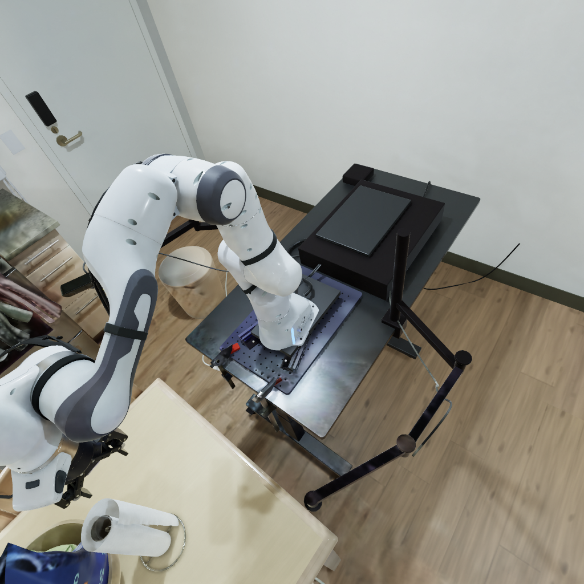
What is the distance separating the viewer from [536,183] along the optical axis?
5.614 ft

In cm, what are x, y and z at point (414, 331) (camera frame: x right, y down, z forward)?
(70.4, 22.4, 211.8)

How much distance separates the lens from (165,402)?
121.6 cm

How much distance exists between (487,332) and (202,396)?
162.3 centimetres

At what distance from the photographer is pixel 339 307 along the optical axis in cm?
130.7

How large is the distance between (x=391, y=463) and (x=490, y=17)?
187.6cm

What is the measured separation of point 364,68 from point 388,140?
0.378 m

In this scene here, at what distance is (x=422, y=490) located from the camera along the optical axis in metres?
1.625

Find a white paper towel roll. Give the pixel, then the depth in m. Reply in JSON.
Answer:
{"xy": [128, 524], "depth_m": 0.784}

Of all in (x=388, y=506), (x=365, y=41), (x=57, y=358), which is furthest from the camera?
(x=365, y=41)

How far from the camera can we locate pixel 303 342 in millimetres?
1190

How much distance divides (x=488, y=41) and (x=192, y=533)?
197.4 cm

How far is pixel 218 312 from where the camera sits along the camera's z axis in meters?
1.391

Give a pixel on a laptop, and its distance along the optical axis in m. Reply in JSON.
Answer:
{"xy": [361, 231], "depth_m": 1.392}

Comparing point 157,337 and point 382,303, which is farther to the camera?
point 157,337

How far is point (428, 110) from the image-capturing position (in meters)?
1.776

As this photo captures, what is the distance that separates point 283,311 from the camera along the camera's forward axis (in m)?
1.082

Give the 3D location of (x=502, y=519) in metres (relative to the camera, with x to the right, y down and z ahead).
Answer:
(0.865, 0.935, 1.518)

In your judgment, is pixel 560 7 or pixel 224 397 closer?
pixel 560 7
